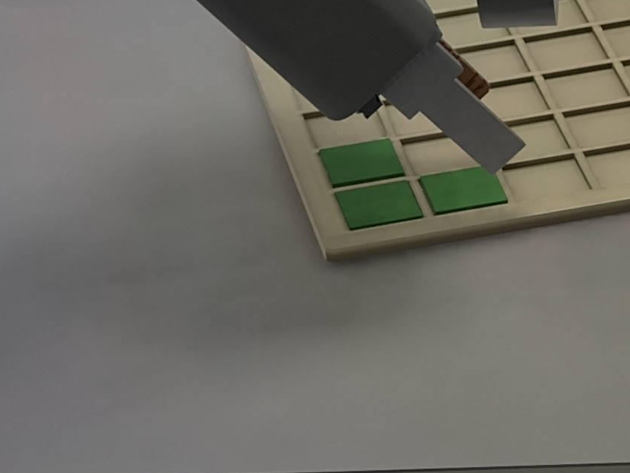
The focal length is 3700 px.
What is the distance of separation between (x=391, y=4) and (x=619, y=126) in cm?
17.9

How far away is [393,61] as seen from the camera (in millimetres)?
1143

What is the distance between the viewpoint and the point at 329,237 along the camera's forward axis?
48.72 inches

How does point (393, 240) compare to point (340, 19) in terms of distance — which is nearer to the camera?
point (340, 19)

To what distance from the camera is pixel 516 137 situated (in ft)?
4.006

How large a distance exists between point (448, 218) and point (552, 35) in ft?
0.427

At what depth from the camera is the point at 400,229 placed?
1.239 meters

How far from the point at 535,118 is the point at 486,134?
8.2cm

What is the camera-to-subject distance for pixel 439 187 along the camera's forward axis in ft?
4.125

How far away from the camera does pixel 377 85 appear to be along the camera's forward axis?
1146 millimetres

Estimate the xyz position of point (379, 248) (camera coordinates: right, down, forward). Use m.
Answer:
(0.021, 0.004, 1.235)

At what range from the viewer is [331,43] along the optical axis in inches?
44.68

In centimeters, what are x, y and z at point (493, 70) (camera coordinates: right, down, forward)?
(6.4, -6.0, 133.0)

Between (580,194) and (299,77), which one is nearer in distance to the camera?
(299,77)

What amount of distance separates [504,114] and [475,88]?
0.164 feet

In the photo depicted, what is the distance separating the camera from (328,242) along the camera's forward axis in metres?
1.235
